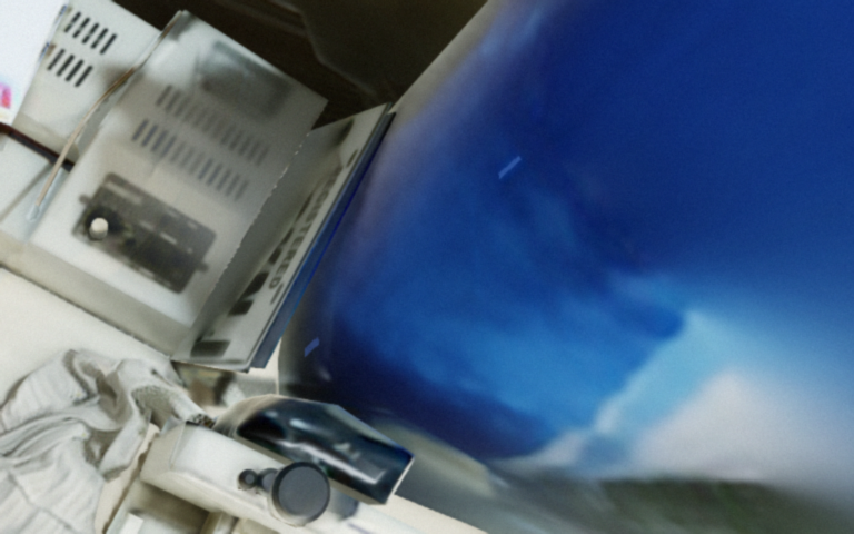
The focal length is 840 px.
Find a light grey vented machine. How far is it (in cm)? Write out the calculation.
Pixel: (147, 194)
Edges: (53, 291), (213, 28)
Span in the image = sqrt((213 - 53)^2 + (291 - 28)^2) = 308 px
Real span: about 22.1 cm
Depth = focal length * real span / span in the image = 840 * 22.1 / 308 = 60.3 cm
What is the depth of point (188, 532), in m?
0.574
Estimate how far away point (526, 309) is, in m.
0.470
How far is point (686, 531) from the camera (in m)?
0.602
